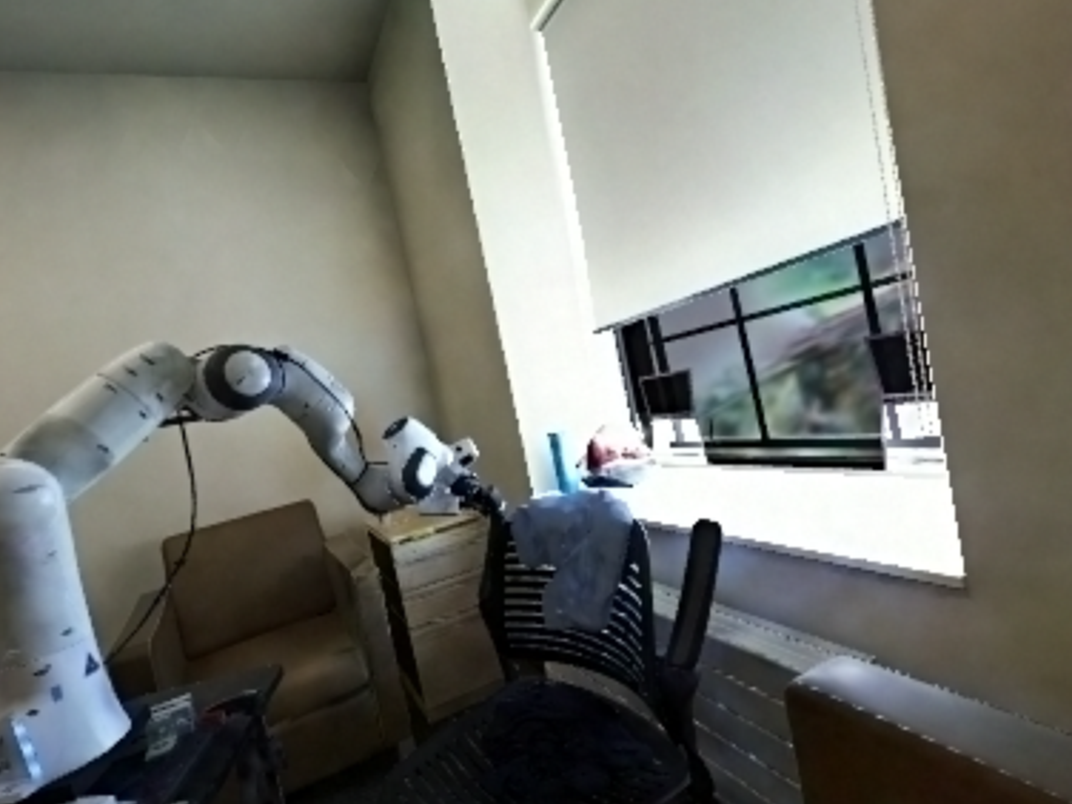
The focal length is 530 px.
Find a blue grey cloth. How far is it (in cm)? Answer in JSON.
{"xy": [591, 517], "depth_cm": 99.6}
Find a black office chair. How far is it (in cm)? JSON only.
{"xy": [662, 668], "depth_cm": 83.1}
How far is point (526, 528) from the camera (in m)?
1.17
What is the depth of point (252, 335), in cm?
236.6
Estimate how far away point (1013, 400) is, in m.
0.65
